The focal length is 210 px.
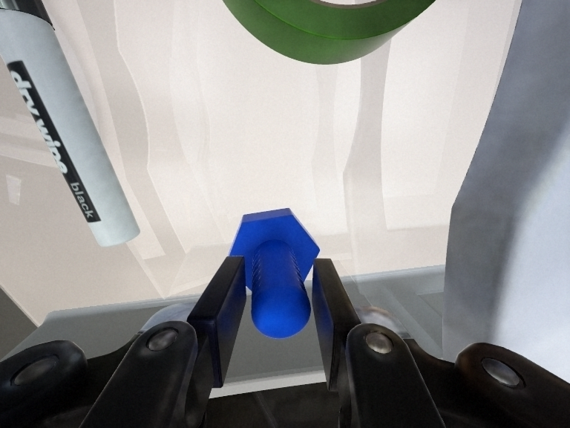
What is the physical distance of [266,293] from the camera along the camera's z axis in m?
0.073

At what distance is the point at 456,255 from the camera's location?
60 millimetres

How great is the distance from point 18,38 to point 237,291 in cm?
11.5

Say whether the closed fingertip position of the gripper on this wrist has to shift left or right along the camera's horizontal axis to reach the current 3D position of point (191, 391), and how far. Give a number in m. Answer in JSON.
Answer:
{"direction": "left", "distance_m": 0.016}

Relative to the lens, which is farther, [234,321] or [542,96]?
[234,321]

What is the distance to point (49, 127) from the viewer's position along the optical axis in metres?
0.081

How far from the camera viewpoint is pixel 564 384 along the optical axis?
34 millimetres

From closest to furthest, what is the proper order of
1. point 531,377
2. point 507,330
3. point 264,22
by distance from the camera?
point 531,377, point 507,330, point 264,22

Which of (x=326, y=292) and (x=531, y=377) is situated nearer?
(x=531, y=377)

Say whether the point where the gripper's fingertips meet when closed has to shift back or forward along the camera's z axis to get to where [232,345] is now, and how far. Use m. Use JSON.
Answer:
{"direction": "back", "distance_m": 0.022}

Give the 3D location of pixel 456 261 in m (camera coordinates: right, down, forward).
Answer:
(0.049, 0.014, 0.061)

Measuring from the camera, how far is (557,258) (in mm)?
50

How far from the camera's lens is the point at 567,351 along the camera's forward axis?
62 mm

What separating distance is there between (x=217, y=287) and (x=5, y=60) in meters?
0.110

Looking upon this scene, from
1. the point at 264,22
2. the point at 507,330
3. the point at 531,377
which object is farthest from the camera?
the point at 264,22

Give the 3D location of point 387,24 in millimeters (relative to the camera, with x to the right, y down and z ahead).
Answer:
(37, -69, 77)

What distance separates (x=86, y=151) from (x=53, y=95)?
0.068 feet

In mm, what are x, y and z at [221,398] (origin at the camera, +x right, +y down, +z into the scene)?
(-448, 1303, 1489)

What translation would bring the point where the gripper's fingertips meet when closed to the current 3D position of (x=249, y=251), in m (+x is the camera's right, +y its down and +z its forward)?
(-0.016, -0.007, 0.022)

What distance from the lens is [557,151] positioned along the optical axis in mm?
42

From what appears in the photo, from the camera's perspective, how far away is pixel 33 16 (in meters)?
0.074

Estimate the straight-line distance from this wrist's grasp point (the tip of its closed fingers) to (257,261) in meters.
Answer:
0.015

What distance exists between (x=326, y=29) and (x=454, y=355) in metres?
0.121

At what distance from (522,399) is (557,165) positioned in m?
0.044

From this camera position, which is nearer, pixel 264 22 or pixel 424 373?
pixel 424 373

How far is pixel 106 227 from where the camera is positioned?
96 mm
